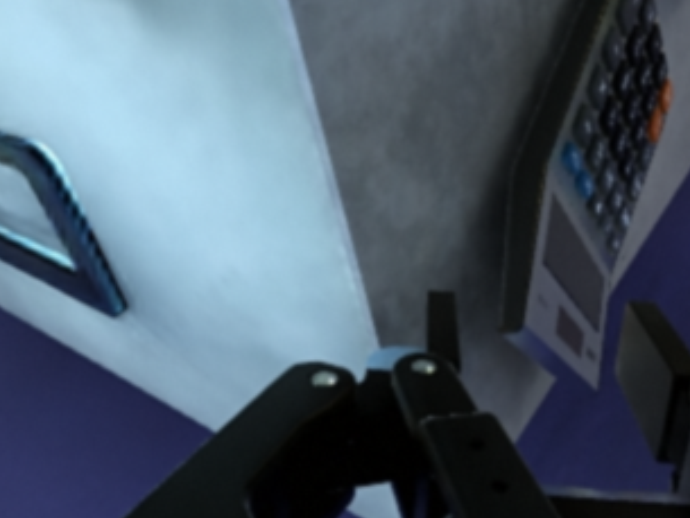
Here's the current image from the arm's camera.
**Question:** Estimate how far from the lens the calculator at (559, 292) is.
1: 10 cm 2: 21 cm 3: 5 cm
**Answer:** 2: 21 cm

**Question:** For point (263, 204) and point (168, 281), which is farther from the camera?
1: point (168, 281) 2: point (263, 204)
**Answer:** 1: point (168, 281)

**Question:** I need to know which is nearer the camera, point (627, 478) or point (80, 102).
1: point (80, 102) 2: point (627, 478)
**Answer:** 1: point (80, 102)

**Question:** Depth of point (256, 73) from the viewer?
1: 20 cm 2: 10 cm 3: 14 cm 4: 7 cm
**Answer:** 3: 14 cm

**Question:** Estimate depth: point (415, 376).
1: 12 cm 2: 21 cm
**Answer:** 1: 12 cm

**Question:** distance camera point (100, 12)
1: 16 cm 2: 31 cm 3: 58 cm
**Answer:** 1: 16 cm

**Question:** I'm wondering how far the calculator at (559, 292) is from point (100, 12).
1: 6 cm 2: 15 cm 3: 10 cm 4: 23 cm
**Answer:** 2: 15 cm

**Question:** Measure point (256, 73) to point (263, 204), straight line.
1: 4 cm 2: 2 cm
**Answer:** 1: 4 cm

